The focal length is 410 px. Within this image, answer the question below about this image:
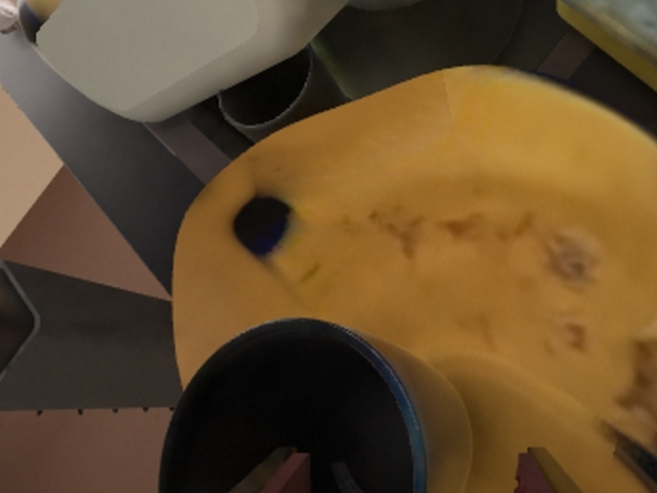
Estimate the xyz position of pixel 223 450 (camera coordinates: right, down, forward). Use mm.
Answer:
(-31, 65, 132)

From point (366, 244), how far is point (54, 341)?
508mm

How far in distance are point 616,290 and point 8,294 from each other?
0.650 metres

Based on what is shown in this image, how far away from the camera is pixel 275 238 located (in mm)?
228

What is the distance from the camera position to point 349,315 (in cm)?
20.2

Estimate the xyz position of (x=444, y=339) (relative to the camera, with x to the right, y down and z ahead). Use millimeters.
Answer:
(53, 42, 173)

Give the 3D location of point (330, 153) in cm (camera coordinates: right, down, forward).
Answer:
(0.6, -4.1, 21.0)

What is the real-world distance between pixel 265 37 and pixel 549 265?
158 millimetres

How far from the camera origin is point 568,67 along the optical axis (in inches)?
7.44

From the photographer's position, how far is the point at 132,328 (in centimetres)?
65.5

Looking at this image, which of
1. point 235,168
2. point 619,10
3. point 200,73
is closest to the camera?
point 619,10

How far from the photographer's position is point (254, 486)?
0.064 metres

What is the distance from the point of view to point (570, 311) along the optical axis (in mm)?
148

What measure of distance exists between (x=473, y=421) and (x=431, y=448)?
0.271ft

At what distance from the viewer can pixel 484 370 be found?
15.9 cm

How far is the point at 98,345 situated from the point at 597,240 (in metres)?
0.625

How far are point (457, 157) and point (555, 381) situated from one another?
0.357 ft

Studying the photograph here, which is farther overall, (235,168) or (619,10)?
(235,168)

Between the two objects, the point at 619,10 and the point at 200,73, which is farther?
the point at 200,73

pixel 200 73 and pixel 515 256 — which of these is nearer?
pixel 515 256

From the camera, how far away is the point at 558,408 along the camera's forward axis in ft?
0.452

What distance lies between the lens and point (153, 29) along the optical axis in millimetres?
241

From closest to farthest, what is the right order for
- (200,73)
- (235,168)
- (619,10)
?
(619,10) < (235,168) < (200,73)
